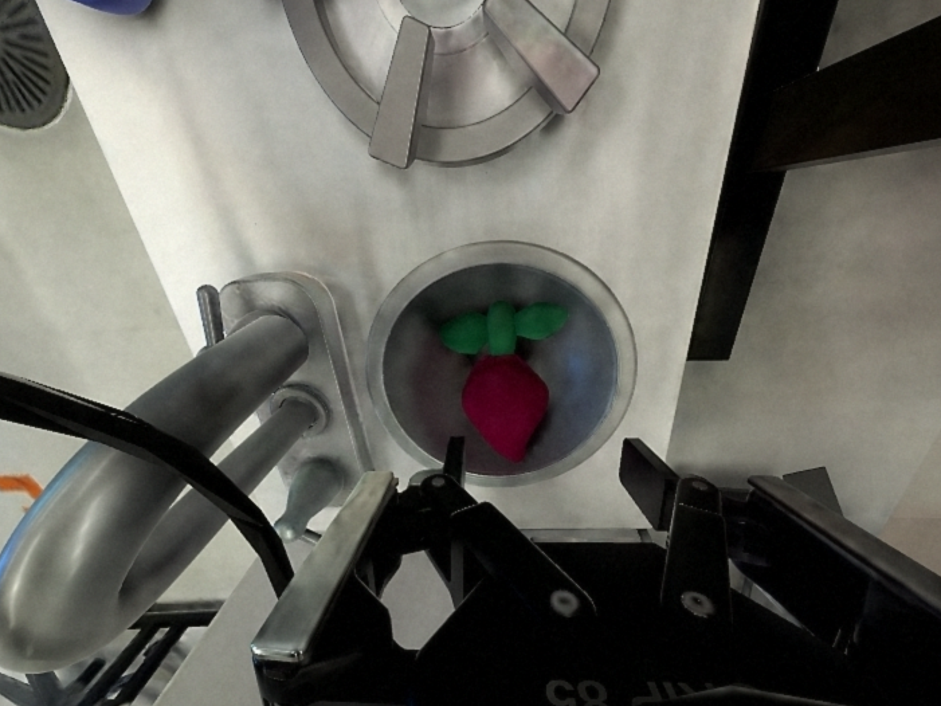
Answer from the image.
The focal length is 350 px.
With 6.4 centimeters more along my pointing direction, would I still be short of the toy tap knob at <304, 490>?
no
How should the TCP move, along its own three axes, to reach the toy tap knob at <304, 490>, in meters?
left: 0.132 meters, then down: 0.042 meters, then forward: 0.028 meters
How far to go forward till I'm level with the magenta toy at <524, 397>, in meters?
about 0.064 meters
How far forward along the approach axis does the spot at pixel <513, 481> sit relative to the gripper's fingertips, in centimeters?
about 6.7 centimeters
